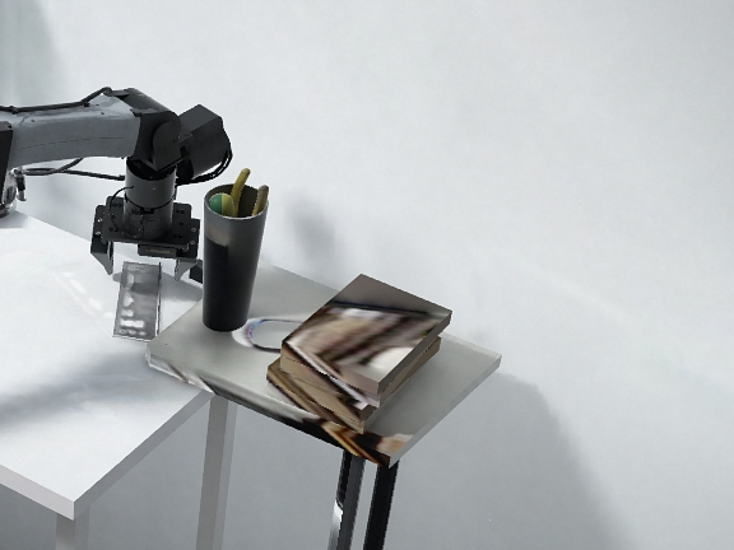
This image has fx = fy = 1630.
From the camera, how far is the black cup at (224, 262)? Reply in plain English. It's roughly 6.0 feet from the lens.
Along the viewing direction, how far away is the grey stand at (195, 352)? Reply in plain English. 6.1 feet, roughly.
Distance of the point at (361, 394) from the lens? Reply in plain English. 5.7 feet, roughly.
Is the metal port shield plate at (139, 293) less than 10 feet from the camera? Return a boolean. True
